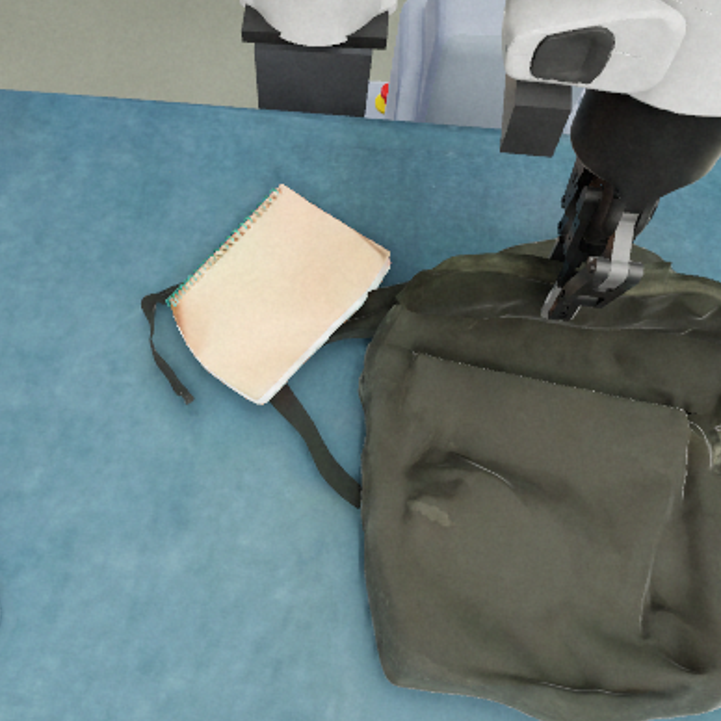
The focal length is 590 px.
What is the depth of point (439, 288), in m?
0.470
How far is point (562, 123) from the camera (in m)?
0.273
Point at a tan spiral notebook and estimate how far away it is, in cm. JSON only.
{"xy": [270, 294], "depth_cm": 57.8}
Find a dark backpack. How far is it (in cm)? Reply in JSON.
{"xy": [582, 513], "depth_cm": 48.8}
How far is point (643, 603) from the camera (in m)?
0.474
